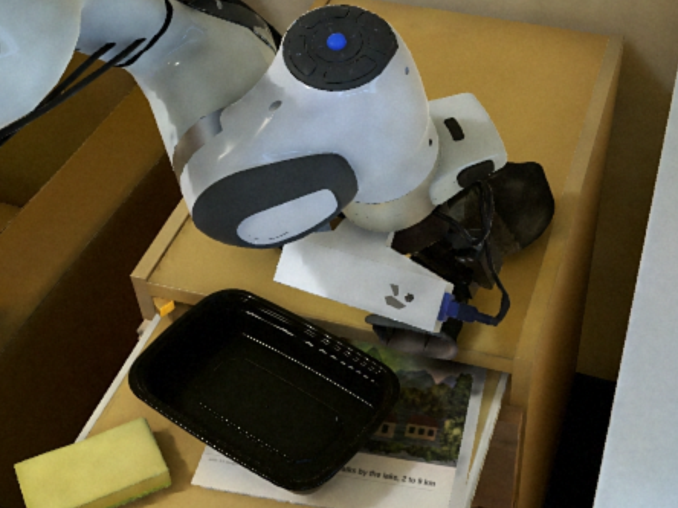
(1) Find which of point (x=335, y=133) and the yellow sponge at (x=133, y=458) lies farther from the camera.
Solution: It's the yellow sponge at (x=133, y=458).
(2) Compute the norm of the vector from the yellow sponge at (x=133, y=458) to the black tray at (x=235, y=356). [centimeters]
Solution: 14.7 cm
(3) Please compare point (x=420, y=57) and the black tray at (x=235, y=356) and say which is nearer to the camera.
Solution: The black tray at (x=235, y=356), by the look of it.
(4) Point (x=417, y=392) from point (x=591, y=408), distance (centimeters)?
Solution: I'd say 88.0 cm.
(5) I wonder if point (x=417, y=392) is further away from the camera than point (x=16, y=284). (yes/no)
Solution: No.
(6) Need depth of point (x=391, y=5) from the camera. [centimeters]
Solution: 135.6 cm or so.
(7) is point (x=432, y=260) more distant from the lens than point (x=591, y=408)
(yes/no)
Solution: No.
